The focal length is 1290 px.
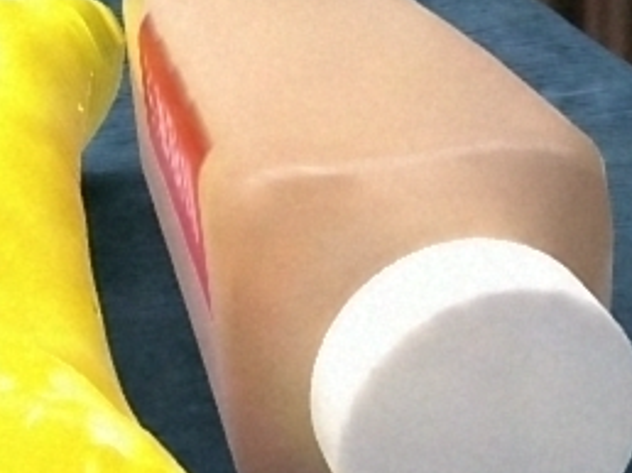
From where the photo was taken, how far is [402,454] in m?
0.149

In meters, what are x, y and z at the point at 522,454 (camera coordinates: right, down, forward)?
(0.025, 0.026, 0.153)

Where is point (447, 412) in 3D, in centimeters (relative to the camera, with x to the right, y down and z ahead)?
(1.5, 2.0, 14.8)

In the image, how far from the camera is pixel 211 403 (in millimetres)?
216

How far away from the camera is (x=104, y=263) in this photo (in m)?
0.270

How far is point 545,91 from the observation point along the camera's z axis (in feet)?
1.171

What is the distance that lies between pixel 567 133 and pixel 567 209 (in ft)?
0.037

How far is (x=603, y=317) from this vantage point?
14.8 cm

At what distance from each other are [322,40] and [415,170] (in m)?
0.057

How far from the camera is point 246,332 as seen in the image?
0.165 meters

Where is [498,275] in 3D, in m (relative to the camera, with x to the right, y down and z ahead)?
(0.021, 0.004, 0.146)

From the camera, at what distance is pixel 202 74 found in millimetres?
202

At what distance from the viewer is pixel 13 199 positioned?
0.583 ft

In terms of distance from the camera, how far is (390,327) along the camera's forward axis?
145 millimetres
